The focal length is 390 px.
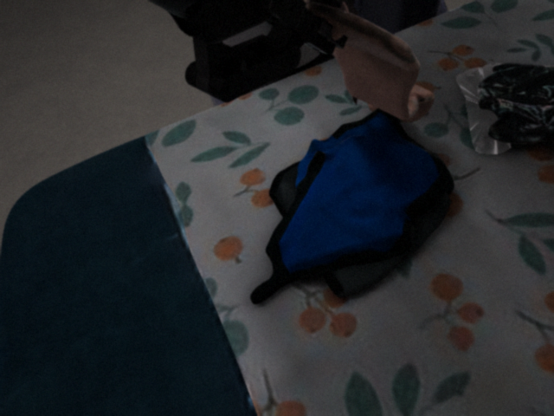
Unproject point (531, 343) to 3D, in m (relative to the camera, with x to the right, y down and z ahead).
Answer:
(0.173, 0.092, 0.267)

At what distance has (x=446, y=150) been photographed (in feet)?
1.227

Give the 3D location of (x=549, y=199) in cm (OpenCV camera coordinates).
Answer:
(22.8, -0.7, 32.7)

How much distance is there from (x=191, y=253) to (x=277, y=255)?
0.082 meters

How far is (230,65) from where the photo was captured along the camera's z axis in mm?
183

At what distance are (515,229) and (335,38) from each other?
21.6 cm

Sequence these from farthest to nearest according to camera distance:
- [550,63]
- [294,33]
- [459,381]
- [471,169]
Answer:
[550,63], [471,169], [459,381], [294,33]

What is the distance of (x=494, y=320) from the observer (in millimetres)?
279

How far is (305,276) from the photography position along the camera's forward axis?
31.2cm

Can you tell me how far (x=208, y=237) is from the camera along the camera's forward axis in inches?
14.08

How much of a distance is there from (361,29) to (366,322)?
0.199 metres

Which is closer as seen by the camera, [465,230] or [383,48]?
[383,48]

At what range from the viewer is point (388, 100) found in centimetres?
29.5

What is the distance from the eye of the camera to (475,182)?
13.70 inches

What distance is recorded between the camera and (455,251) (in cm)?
31.3

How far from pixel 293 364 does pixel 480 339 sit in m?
0.133

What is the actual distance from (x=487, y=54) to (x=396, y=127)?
0.171 metres

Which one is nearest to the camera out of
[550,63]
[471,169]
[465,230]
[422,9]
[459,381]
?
[459,381]

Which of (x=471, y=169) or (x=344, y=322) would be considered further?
(x=471, y=169)

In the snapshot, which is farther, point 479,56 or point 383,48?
point 479,56

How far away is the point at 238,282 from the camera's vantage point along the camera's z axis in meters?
0.326

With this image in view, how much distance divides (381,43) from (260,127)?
228mm

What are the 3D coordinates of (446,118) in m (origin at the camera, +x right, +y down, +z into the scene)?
(0.172, -0.091, 0.398)
